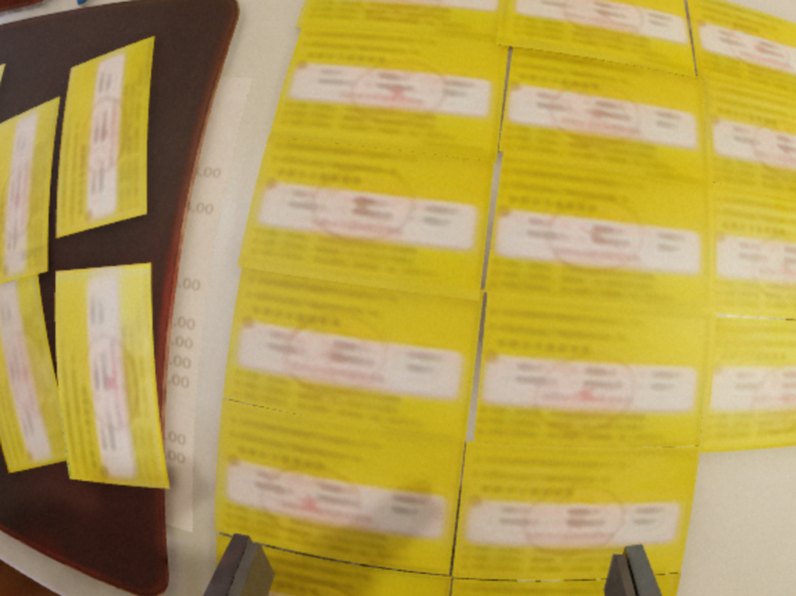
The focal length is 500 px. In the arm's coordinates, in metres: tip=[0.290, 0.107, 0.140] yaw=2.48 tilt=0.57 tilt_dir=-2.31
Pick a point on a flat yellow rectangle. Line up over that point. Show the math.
Flat yellow rectangle: at (110, 416)
Spot straight below the gripper: (437, 494)
Gap right in the image ≈ -0.135 m
Gap up in the image ≈ 0.017 m
Image right, in the arm's axes = (cos(yaw), sin(yaw)) = (cos(2.48), sin(2.48)) = (-0.789, 0.614)
Image up, in the arm's axes = (-sin(yaw), cos(yaw)) = (-0.614, -0.789)
Move = gap right * image right + gap up * image up = -0.135 * (-0.789, 0.614) + 0.017 * (-0.614, -0.789) = (0.096, -0.096) m
New position = tip + move = (0.290, 0.107) + (0.096, -0.096) = (0.386, 0.011) m
Length of the move = sqrt(0.096^2 + (-0.096)^2) = 0.136 m
Lined up already (within 0.02 m)? 0.136 >= 0.02, so no
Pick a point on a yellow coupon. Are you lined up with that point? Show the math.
Yellow coupon: at (795, 248)
Spot straight below the gripper: (437, 494)
Gap right in the image ≈ 0.155 m
Gap up in the image ≈ 0.090 m
Image right, in the arm's axes = (cos(yaw), sin(yaw)) = (cos(2.48), sin(2.48)) = (-0.789, 0.614)
Image up, in the arm's axes = (-sin(yaw), cos(yaw)) = (-0.614, -0.789)
Move = gap right * image right + gap up * image up = 0.155 * (-0.789, 0.614) + 0.090 * (-0.614, -0.789) = (-0.178, 0.024) m
New position = tip + move = (0.290, 0.107) + (-0.178, 0.024) = (0.112, 0.131) m
Length of the move = sqrt((-0.178)^2 + 0.024^2) = 0.180 m
Lined up (within 0.02 m)? 0.180 >= 0.02, so no
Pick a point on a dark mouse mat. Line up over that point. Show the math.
Dark mouse mat: at (60, 507)
Spot straight below the gripper: (437, 494)
Gap right in the image ≈ -0.170 m
Gap up in the image ≈ -0.032 m
Image right, in the arm's axes = (cos(yaw), sin(yaw)) = (cos(2.48), sin(2.48)) = (-0.789, 0.614)
Image up, in the arm's axes = (-sin(yaw), cos(yaw)) = (-0.614, -0.789)
Move = gap right * image right + gap up * image up = -0.170 * (-0.789, 0.614) + (-0.032) * (-0.614, -0.789) = (0.154, -0.079) m
New position = tip + move = (0.290, 0.107) + (0.154, -0.079) = (0.444, 0.028) m
Length of the move = sqrt(0.154^2 + (-0.079)^2) = 0.173 m
Lined up already (within 0.02 m)? 0.173 >= 0.02, so no
